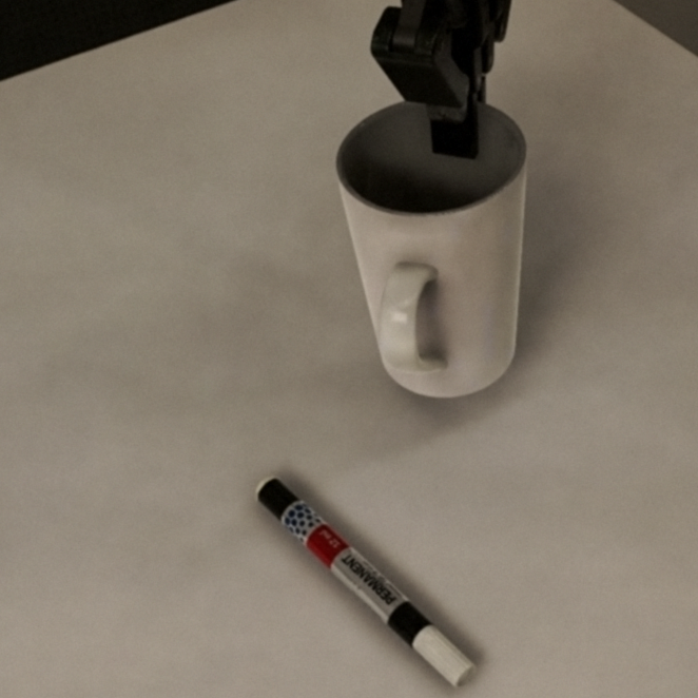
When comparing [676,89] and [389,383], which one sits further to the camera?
[676,89]

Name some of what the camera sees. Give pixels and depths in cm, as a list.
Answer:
- white mug (435, 297): 53.3 cm

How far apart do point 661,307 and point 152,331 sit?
295 millimetres

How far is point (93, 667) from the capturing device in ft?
1.77

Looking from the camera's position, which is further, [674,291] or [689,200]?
[689,200]

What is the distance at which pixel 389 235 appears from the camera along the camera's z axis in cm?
50.9

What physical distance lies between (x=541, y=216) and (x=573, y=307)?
8.3cm

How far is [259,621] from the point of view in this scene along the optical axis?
550 millimetres

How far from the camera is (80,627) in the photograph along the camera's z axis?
0.56 meters

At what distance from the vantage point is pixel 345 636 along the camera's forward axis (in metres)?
0.54

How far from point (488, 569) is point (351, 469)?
92mm

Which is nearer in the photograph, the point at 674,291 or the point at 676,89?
the point at 674,291

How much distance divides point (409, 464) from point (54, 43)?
2.554 feet

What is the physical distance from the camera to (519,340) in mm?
662

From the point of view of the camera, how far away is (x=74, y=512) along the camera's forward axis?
0.60 m

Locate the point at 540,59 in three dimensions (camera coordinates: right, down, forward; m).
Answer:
(0.139, -0.210, 0.857)

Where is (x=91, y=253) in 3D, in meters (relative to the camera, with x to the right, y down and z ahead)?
(-0.164, -0.061, 0.748)

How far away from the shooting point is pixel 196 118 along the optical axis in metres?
0.84
